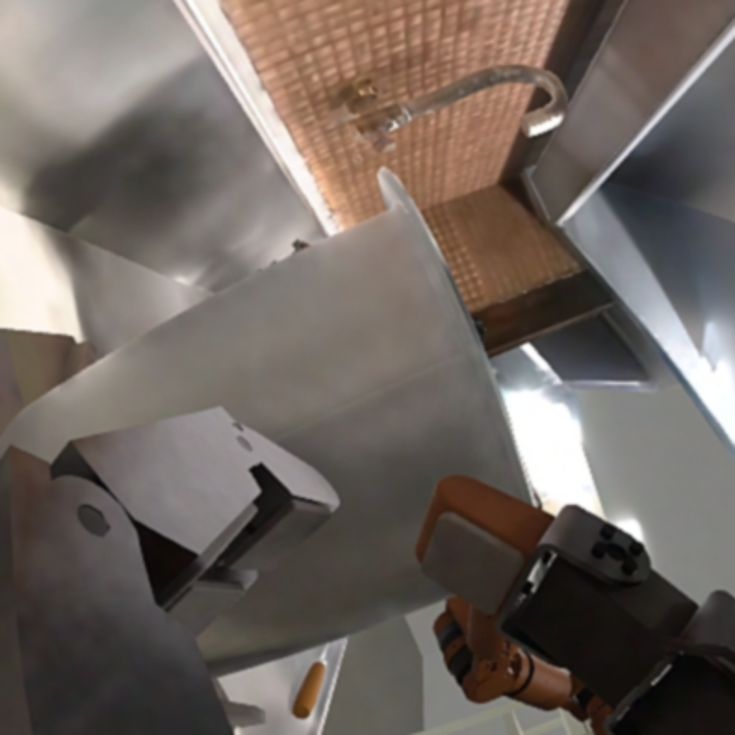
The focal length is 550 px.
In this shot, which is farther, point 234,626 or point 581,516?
point 234,626

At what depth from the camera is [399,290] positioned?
0.557 feet

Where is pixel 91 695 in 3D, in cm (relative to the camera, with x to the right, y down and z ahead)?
(-2.5, 2.9, 3.9)

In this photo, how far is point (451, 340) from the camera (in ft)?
0.521

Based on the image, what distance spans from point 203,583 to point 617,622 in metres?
0.104

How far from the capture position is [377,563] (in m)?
0.165

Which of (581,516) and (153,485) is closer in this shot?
(153,485)

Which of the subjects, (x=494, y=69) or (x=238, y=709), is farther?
(x=494, y=69)

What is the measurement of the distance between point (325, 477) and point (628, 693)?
10.3cm

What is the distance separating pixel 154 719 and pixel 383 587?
13.7 centimetres

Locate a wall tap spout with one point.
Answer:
(457, 88)

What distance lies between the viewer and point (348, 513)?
0.522 ft

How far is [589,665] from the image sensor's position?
4.43 inches

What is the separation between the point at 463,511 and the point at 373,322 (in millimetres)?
65

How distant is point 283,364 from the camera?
169mm

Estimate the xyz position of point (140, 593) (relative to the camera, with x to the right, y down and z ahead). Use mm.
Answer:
(-27, 26, 56)

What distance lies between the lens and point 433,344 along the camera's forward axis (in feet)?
0.524

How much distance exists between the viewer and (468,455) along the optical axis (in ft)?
0.512
